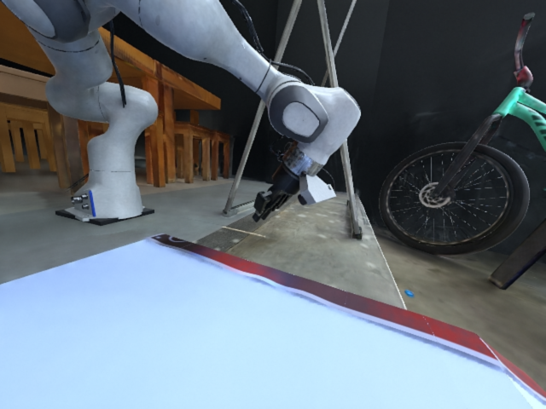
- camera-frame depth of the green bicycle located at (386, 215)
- Approximately 141.6 cm
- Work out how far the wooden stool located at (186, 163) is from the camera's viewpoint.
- Approximately 151.2 cm
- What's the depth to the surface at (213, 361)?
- Approximately 20.8 cm
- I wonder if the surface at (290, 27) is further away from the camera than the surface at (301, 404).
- Yes
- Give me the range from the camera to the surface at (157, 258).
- Approximately 40.3 cm
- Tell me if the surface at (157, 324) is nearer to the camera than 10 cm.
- No
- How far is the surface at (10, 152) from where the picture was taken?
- Approximately 138.9 cm
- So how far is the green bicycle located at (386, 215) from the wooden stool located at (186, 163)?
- Approximately 150.0 cm
